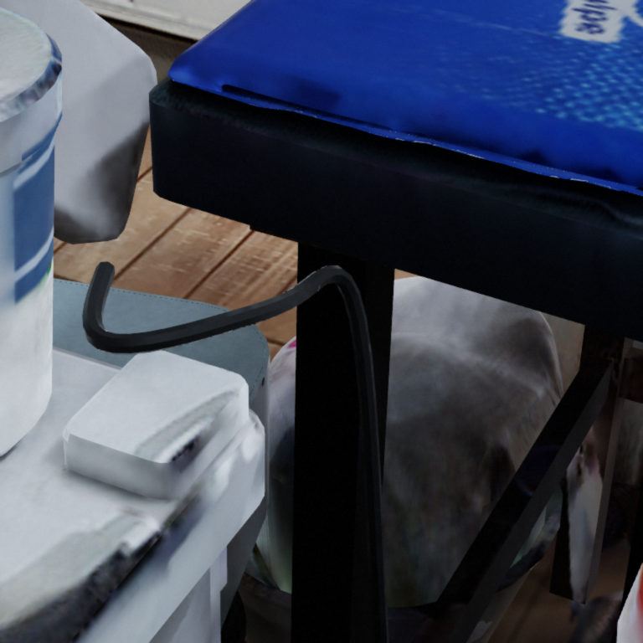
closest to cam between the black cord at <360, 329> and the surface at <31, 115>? The surface at <31, 115>.
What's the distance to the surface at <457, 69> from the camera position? 69.0 cm.
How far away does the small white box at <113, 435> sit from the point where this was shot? 48.6 cm.
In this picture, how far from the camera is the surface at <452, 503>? 129.6 cm.
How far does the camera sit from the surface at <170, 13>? 234.7 cm.
